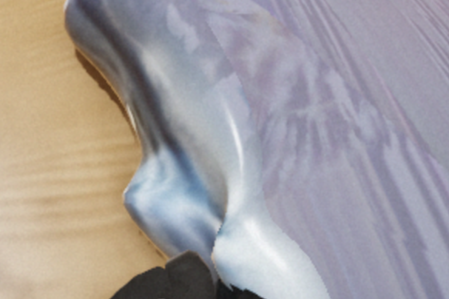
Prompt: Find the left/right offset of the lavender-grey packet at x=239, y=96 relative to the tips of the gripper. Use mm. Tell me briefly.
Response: Maybe 9 millimeters to the right.

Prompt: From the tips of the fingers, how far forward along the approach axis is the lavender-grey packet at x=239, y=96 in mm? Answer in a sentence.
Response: That'd be 30 millimeters.

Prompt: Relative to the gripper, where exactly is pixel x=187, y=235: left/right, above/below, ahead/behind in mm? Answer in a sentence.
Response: Shift 7 millimeters to the left, 6 millimeters up and 16 millimeters forward.

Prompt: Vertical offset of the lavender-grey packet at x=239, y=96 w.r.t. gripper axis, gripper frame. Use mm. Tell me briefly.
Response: 51 millimeters up relative to the gripper axis.

